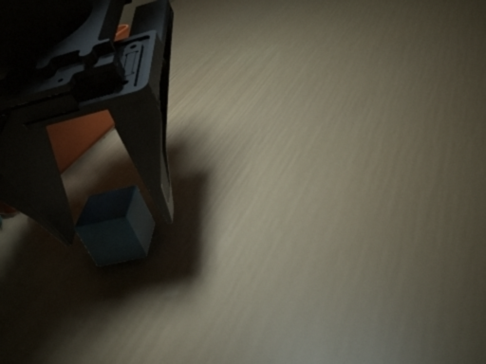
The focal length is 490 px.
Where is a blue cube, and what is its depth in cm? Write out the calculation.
Position in the image: (127, 227)
Opposite edges: (78, 235), (152, 218)
Size in the image = sqrt((152 - 78)^2 + (235 - 218)^2) = 76 px
Real size ≈ 4.3 cm
Distance from the camera = focal length * real size / size in the image = 490 * 4.3 / 76 = 27.7 cm
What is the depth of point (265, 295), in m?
0.22
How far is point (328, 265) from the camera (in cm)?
22.7
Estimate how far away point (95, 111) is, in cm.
21.1
